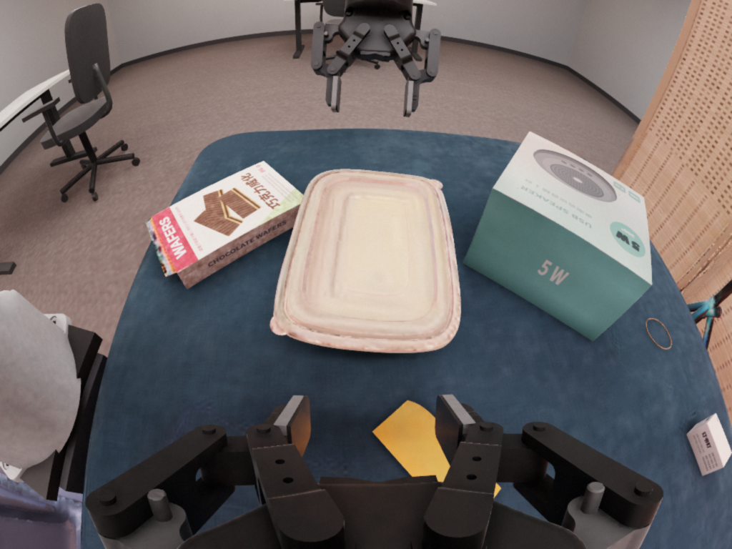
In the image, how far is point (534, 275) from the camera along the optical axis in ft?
0.876

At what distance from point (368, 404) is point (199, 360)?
14.3 centimetres

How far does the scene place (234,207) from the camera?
12.26 inches

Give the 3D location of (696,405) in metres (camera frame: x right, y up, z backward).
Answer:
(0.384, -0.152, -0.209)

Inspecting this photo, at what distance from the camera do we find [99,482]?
158mm

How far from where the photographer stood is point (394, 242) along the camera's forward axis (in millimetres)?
250

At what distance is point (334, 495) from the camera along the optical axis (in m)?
0.065

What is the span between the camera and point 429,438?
21.0cm

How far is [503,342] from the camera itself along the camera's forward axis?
0.863 ft

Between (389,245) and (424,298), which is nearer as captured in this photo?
(424,298)

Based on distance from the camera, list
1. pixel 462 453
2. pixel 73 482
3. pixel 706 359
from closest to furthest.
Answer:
pixel 462 453
pixel 73 482
pixel 706 359

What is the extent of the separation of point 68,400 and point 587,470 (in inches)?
13.43

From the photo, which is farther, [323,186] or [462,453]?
[323,186]

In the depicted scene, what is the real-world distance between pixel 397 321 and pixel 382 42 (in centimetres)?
28.3

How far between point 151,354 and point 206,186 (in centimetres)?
23.5

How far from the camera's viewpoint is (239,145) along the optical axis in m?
0.439

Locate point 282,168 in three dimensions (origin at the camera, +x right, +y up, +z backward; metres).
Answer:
(-0.110, 0.140, -0.401)
